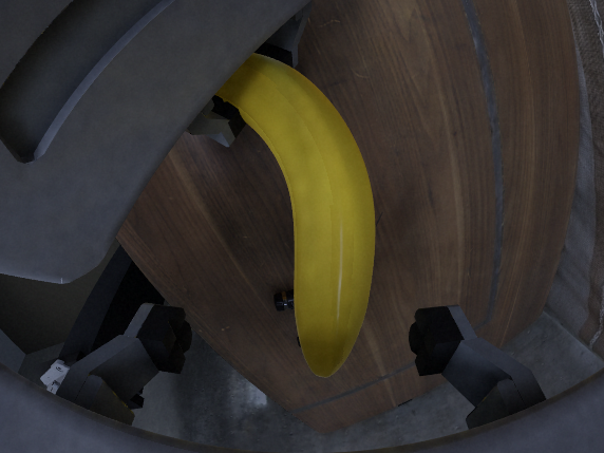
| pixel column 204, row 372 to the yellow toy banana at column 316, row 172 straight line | 110 centimeters. |
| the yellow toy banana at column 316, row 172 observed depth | 10 centimeters. |
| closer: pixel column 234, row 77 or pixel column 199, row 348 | Pixel column 234, row 77. |
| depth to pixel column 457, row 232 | 35 centimeters. |
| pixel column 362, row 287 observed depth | 10 centimeters. |
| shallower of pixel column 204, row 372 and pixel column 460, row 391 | Pixel column 460, row 391. |
